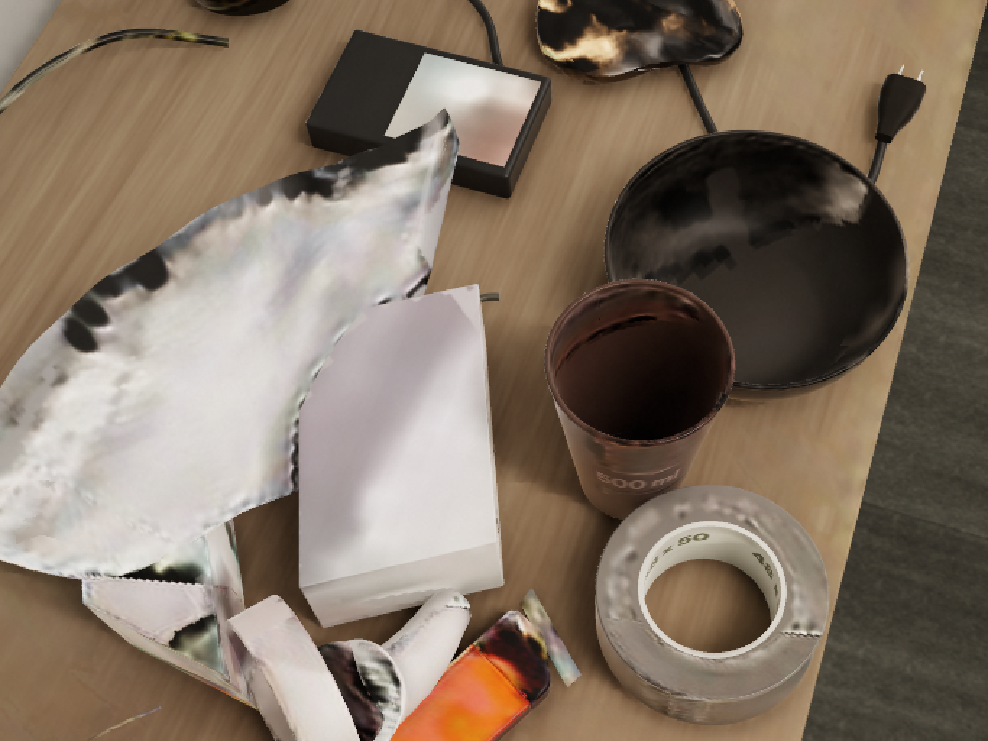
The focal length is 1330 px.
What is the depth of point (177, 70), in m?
0.900
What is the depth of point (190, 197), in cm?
85.2
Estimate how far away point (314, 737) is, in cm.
60.4
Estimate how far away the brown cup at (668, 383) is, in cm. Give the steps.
True span ~ 8.7 cm
Edges: (559, 419), (734, 362)
Span in the image = sqrt((734 - 559)**2 + (419 - 362)**2) = 184 px
Depth = focal length * true span / span in the image = 1330 * 8.7 / 184 = 62.9 cm
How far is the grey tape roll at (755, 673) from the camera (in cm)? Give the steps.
True span ~ 12.2 cm
Edges: (712, 485), (712, 725)
Span in the image = 725 - 485 = 240 px
Depth = focal length * true span / span in the image = 1330 * 12.2 / 240 = 67.6 cm
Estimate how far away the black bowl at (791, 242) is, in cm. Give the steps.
True span ~ 16.9 cm
Edges: (659, 154), (869, 355)
Span in the image = sqrt((869 - 659)**2 + (355 - 154)**2) = 291 px
Depth = focal length * true span / span in the image = 1330 * 16.9 / 291 = 77.2 cm
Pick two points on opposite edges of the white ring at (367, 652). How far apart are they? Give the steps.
True span ~ 12.0 cm
Edges: (260, 713), (465, 599)
Span in the image = sqrt((465 - 260)**2 + (713 - 599)**2) = 235 px
